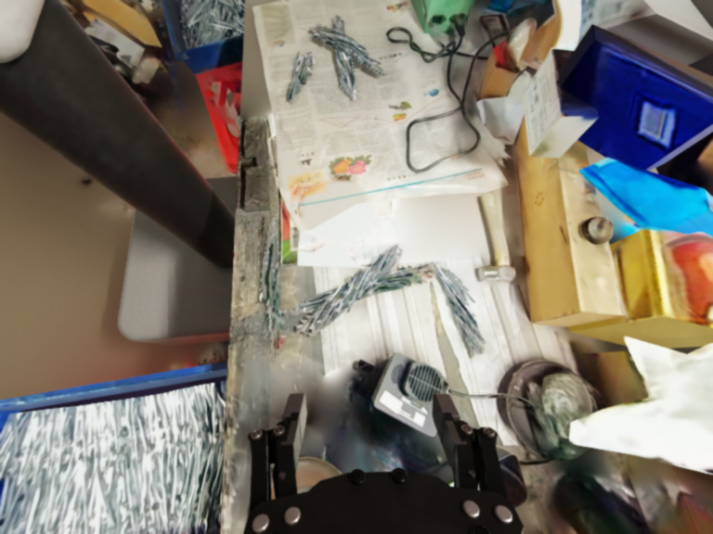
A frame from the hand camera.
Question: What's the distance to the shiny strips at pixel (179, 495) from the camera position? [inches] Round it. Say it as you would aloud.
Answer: Eighteen inches.

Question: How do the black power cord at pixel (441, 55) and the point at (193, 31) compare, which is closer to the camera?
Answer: The black power cord at pixel (441, 55).

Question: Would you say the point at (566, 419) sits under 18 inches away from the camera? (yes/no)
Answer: Yes.

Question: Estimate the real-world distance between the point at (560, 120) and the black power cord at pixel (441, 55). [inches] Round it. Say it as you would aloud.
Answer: Thirteen inches.

